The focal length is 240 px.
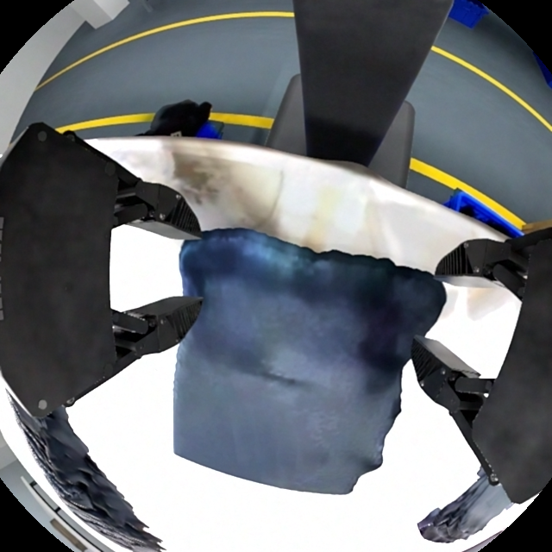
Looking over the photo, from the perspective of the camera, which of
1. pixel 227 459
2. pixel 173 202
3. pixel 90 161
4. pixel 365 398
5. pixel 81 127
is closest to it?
pixel 90 161

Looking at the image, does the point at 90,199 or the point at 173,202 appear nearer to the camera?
the point at 90,199

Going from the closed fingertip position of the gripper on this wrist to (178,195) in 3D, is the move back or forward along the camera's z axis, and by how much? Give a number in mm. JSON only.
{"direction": "back", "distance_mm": 48}

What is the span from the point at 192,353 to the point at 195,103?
3.113 ft

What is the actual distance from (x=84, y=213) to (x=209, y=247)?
143mm

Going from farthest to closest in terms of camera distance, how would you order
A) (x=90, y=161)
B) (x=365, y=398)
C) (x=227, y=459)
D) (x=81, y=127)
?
1. (x=81, y=127)
2. (x=227, y=459)
3. (x=365, y=398)
4. (x=90, y=161)

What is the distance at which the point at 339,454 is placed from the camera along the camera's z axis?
0.630 ft

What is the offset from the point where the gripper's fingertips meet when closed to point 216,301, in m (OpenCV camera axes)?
(0.016, 0.029, 0.023)

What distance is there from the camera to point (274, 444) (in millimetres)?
201

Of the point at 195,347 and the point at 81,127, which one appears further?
the point at 81,127

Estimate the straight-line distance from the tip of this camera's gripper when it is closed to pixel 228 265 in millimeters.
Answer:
33

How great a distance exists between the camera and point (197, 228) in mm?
165

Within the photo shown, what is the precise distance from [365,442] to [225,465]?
16.2cm

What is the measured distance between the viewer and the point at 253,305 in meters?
0.20

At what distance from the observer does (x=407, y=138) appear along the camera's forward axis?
0.58 meters

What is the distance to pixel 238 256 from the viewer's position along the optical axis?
19.3cm

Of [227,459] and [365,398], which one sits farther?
[227,459]

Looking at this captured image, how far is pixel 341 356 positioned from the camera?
189mm

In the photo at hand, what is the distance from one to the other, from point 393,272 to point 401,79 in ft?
0.91

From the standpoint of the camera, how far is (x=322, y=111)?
0.36 m

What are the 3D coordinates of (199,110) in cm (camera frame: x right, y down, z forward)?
(-29.3, -63.4, 71.8)

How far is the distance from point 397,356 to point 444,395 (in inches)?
3.64

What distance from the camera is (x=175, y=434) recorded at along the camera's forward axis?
0.22 meters

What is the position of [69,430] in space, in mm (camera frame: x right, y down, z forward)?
(-411, 308, 264)

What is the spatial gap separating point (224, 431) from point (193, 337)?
0.360ft

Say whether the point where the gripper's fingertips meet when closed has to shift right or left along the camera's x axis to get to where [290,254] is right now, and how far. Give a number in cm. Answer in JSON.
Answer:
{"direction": "right", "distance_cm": 8.0}

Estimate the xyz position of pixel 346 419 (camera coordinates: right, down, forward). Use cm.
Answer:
(6.7, 13.7, 19.0)
